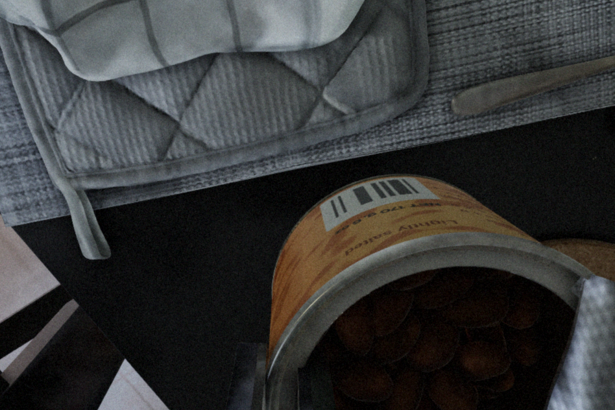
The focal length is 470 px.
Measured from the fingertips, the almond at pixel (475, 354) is five centimetres away.
